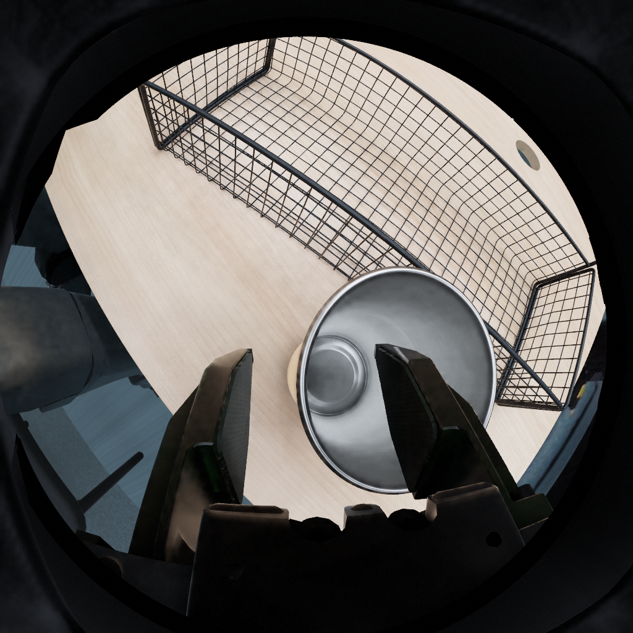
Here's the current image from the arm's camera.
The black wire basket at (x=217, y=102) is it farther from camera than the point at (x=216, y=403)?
yep
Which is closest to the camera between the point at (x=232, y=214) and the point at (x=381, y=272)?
the point at (x=381, y=272)
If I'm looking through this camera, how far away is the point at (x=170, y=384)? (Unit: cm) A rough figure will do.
19 cm
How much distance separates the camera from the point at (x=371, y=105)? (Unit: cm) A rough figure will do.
27 cm
